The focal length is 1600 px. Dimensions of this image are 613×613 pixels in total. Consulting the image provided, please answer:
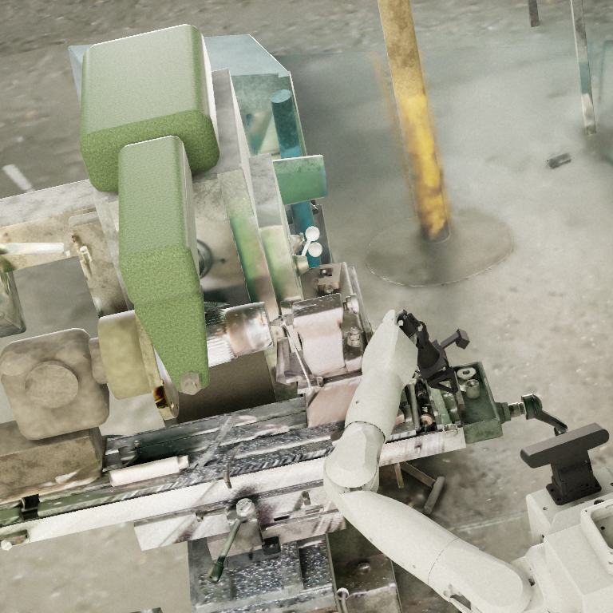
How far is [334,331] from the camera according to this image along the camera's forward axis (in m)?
3.741

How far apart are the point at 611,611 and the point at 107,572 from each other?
2.461 m

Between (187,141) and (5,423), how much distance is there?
825 mm

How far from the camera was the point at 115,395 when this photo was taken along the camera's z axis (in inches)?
146.47

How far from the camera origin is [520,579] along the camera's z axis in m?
3.143

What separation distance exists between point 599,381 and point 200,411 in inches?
68.76

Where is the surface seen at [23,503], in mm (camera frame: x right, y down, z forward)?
(-682, 474, 3857)

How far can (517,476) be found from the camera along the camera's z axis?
5.062 metres

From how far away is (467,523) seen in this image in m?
4.935

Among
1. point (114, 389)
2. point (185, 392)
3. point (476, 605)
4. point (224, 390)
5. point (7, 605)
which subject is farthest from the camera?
point (7, 605)

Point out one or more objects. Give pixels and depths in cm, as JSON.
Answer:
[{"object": "metal cylinder", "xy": [165, 468], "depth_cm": 378.2}, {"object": "lever", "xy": [216, 570], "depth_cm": 370.5}, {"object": "ball levers", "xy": [300, 259], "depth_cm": 407.1}]

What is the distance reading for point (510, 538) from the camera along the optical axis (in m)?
4.845

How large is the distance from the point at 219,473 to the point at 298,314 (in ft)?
1.385

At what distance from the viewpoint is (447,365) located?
3.781m

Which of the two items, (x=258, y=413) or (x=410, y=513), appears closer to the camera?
(x=410, y=513)

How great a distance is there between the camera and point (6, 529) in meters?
3.777

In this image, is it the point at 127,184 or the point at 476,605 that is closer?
the point at 476,605

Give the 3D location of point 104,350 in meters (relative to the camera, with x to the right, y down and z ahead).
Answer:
(-0.463, 0.100, 3.673)
